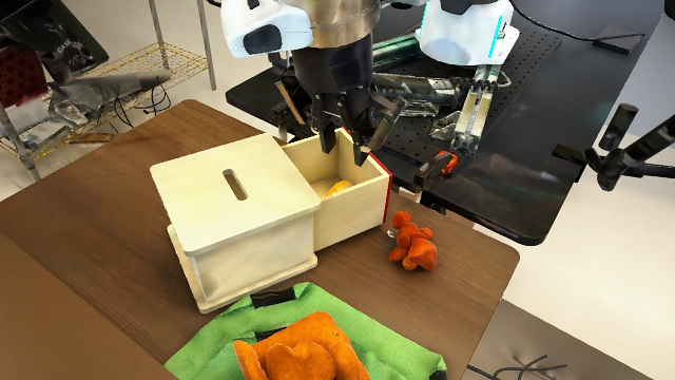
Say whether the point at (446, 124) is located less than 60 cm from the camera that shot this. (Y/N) N
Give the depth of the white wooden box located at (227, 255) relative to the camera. 48.3 cm
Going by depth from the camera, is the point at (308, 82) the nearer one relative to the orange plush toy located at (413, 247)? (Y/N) Y
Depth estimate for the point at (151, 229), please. 60.8 cm
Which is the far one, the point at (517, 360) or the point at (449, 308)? The point at (517, 360)
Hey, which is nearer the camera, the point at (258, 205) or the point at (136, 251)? The point at (258, 205)
